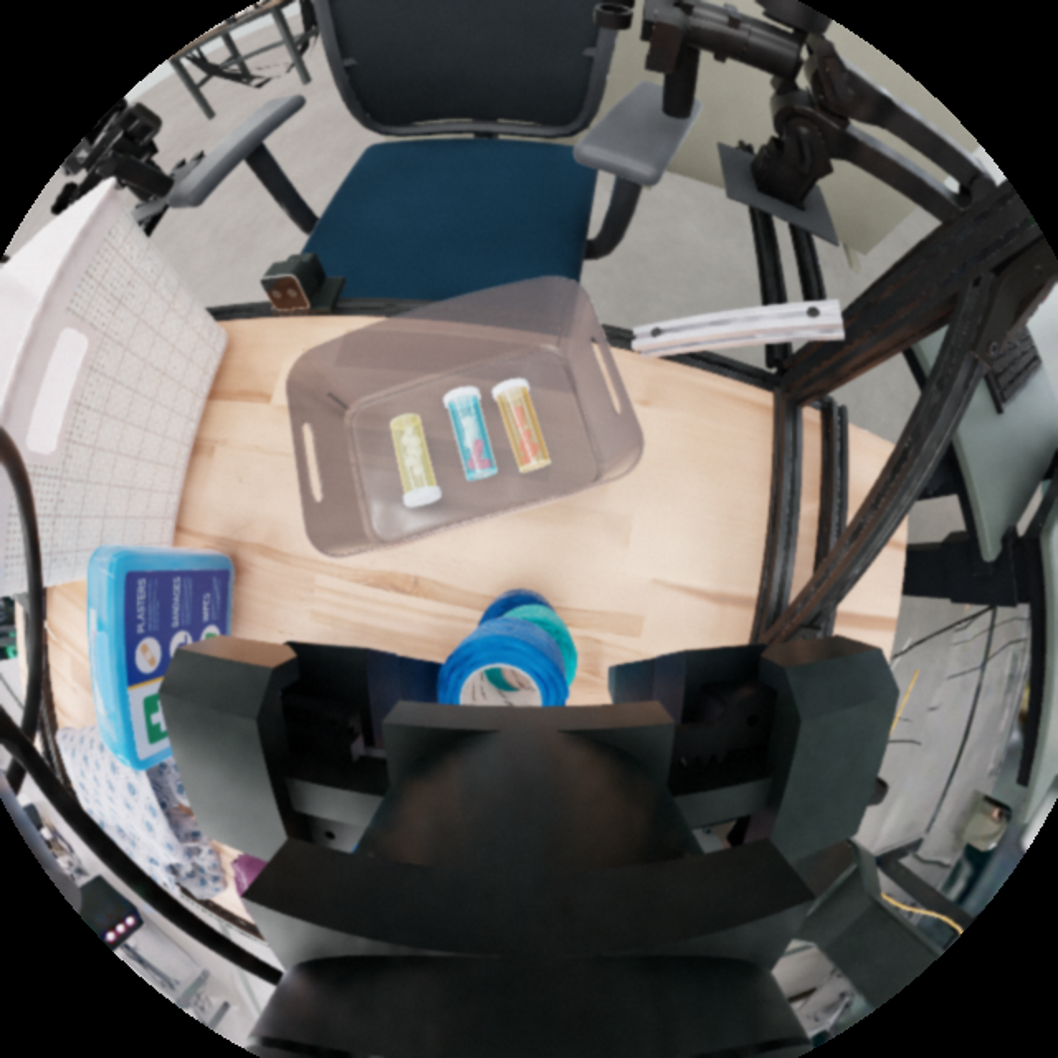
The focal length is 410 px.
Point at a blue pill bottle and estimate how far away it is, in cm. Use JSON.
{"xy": [465, 420], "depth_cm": 27.0}
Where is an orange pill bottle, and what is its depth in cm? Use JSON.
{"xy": [531, 460], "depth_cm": 27.0}
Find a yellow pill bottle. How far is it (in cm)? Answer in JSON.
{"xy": [404, 427], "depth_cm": 27.1}
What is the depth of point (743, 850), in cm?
2.7
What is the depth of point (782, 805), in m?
0.062
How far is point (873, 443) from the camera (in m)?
0.298
